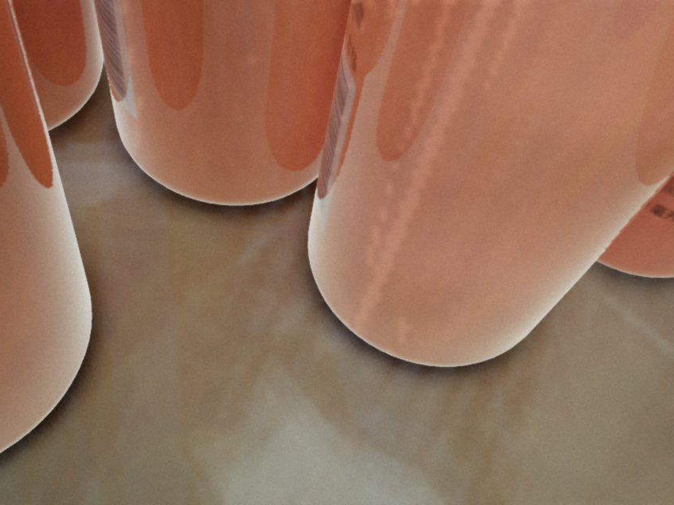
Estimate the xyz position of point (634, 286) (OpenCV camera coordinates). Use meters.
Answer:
(0.079, 0.009, 0.170)

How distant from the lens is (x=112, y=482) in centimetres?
12.2

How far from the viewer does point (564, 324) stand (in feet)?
0.523

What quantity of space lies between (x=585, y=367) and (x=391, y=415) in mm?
50

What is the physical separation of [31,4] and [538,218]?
112 millimetres

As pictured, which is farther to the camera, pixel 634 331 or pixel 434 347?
pixel 634 331

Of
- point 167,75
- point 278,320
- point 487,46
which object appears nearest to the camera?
point 487,46

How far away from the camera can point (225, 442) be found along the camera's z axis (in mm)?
130

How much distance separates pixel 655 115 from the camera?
0.079 m

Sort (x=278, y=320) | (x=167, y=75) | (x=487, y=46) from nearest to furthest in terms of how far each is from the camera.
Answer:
(x=487, y=46)
(x=167, y=75)
(x=278, y=320)

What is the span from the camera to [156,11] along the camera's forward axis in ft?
0.376

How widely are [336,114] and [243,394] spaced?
0.062 m

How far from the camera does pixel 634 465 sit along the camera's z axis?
0.463ft

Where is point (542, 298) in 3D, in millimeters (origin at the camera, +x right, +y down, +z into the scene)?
(38, 9, 120)

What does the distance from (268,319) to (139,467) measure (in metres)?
0.041

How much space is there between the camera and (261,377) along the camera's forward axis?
0.455ft

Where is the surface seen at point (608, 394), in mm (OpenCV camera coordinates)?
(63, 33, 150)

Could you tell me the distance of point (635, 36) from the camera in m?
0.069

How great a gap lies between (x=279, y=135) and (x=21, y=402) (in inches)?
2.85

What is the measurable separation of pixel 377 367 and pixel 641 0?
97 mm

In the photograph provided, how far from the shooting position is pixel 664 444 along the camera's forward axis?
5.72 inches

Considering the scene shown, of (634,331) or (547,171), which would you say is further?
(634,331)

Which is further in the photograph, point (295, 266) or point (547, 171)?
point (295, 266)
